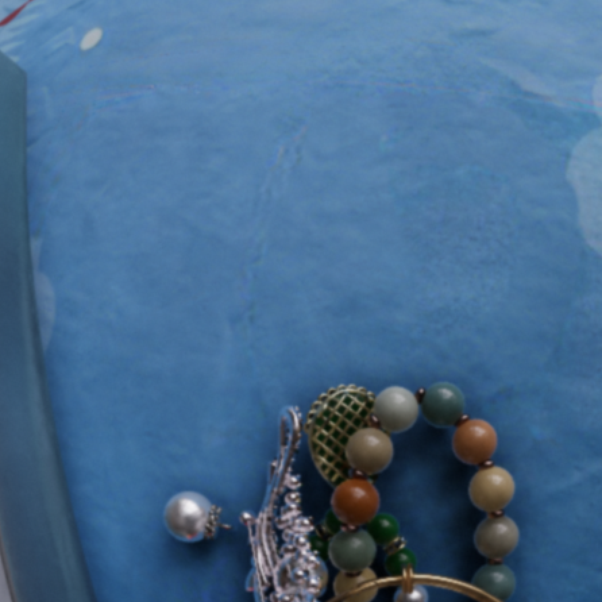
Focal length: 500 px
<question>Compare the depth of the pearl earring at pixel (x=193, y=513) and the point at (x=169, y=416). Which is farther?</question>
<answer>The point at (x=169, y=416).</answer>
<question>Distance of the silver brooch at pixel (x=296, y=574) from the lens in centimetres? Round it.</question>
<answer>Roughly 9 cm.</answer>
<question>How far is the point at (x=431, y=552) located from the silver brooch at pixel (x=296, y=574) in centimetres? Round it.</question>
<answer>Roughly 4 cm.</answer>
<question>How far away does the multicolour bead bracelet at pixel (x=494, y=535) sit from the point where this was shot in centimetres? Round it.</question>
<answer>Roughly 9 cm.</answer>
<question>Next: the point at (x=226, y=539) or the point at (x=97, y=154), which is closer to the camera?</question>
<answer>The point at (x=226, y=539).</answer>
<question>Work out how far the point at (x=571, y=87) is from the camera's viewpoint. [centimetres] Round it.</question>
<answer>Roughly 12 cm.</answer>
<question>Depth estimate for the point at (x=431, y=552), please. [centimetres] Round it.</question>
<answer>Roughly 11 cm.</answer>
